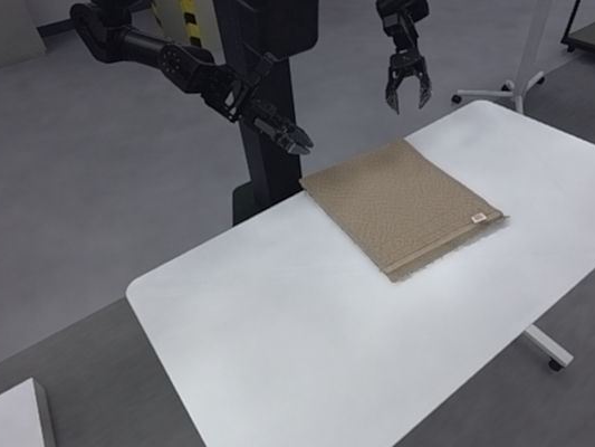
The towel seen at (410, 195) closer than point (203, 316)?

nope

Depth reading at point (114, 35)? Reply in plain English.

Along the camera's viewing axis, point (114, 35) is 1051 mm out.

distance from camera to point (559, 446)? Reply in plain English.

From the lens, point (559, 446) is about 1380 mm away.

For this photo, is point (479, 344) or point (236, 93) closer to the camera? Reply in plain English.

In this photo, of point (479, 344) and point (236, 93), the one closer to the camera is point (479, 344).

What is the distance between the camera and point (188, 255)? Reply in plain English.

The camera is separated from point (188, 255) by 1031 mm.

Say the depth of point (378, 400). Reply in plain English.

Measured from the camera, point (378, 400) is 738 mm away.

